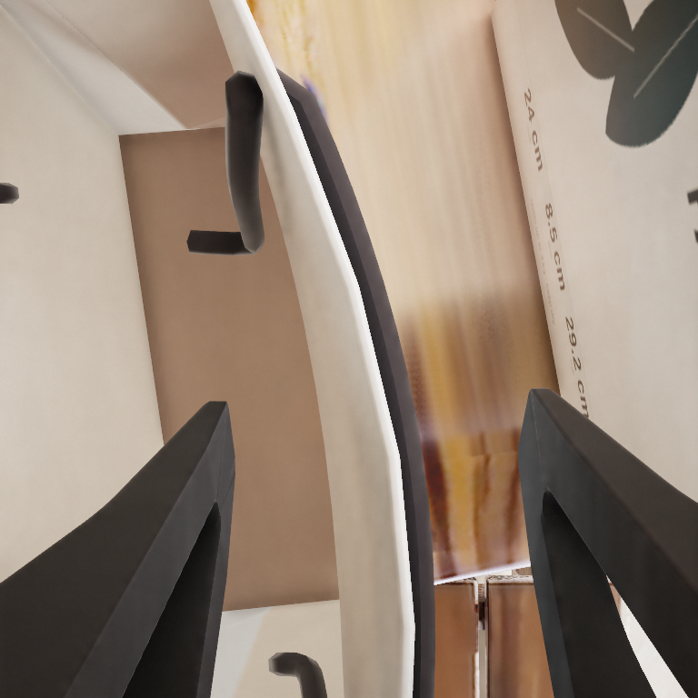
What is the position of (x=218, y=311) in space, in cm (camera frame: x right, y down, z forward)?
(-6.4, -1.9, 37.4)

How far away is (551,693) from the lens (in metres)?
0.748

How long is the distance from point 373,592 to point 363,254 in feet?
0.160

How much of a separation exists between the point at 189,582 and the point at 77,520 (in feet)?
0.514

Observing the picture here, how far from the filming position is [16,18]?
9.13 inches

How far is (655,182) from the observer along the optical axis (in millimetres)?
223

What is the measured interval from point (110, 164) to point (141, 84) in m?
0.108

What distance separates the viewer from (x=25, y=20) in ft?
0.741

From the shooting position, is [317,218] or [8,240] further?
[8,240]

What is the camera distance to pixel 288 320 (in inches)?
14.74

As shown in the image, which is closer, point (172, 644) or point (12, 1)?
point (172, 644)

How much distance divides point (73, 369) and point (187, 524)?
0.610 feet

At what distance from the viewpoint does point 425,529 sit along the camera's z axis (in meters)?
0.096

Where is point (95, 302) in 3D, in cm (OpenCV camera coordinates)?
(-9.8, -1.8, 29.2)

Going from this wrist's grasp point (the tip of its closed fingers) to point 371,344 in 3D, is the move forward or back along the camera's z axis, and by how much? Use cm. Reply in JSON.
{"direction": "back", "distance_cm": 3.0}

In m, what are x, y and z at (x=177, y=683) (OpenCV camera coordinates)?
(-0.021, 0.041, 0.094)

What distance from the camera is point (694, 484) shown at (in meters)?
0.244

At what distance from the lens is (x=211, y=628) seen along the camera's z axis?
0.331 feet

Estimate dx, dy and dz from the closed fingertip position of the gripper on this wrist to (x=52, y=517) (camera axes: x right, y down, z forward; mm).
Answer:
(-91, 37, 107)

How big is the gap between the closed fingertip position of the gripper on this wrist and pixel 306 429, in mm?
265

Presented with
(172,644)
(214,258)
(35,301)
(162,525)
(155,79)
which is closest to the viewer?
(162,525)

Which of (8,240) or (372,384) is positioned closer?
(372,384)

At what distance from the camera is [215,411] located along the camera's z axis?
106 mm

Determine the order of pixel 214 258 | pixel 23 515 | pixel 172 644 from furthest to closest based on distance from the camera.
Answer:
pixel 214 258 → pixel 23 515 → pixel 172 644

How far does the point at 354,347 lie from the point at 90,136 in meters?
0.267

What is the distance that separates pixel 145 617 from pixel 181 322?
0.311m

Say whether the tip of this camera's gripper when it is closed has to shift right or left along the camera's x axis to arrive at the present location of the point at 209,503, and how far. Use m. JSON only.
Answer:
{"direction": "left", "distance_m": 0.022}
